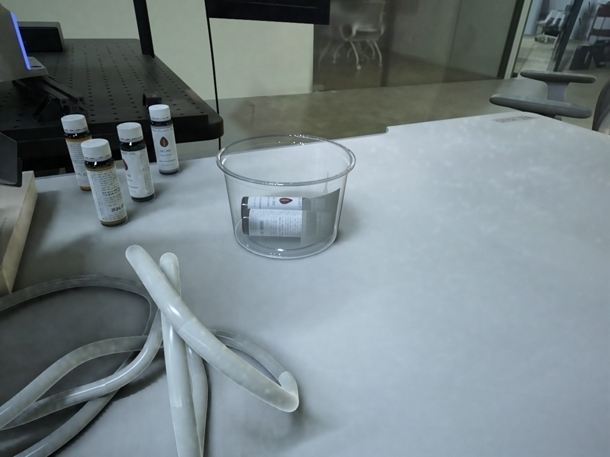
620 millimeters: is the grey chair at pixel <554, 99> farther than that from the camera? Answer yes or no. Yes.
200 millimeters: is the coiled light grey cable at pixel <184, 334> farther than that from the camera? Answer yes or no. No.
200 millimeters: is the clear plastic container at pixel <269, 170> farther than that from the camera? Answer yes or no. Yes.
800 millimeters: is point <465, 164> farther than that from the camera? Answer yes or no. No.
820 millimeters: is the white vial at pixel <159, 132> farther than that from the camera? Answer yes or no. No.
